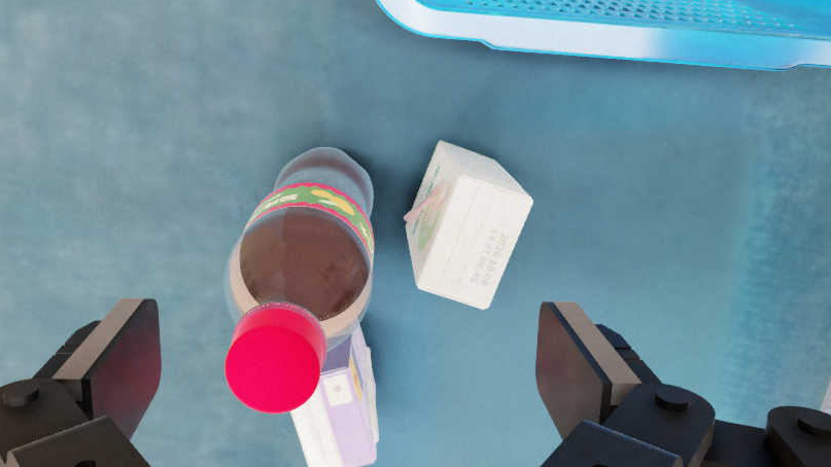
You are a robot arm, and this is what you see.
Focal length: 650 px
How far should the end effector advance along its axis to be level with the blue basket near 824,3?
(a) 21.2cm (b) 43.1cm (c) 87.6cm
a
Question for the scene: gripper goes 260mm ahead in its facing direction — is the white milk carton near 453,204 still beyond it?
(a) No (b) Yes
a
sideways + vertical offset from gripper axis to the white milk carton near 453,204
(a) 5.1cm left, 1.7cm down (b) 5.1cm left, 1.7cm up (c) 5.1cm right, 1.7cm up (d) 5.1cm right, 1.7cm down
d
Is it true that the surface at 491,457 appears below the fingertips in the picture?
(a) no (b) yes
b
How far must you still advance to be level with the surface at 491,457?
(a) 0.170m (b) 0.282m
b
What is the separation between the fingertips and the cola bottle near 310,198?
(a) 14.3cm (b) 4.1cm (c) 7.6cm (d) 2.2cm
a
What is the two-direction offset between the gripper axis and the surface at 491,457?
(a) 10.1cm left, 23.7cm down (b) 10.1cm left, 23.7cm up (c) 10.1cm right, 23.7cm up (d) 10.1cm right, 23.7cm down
d
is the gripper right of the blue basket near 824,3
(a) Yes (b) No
b
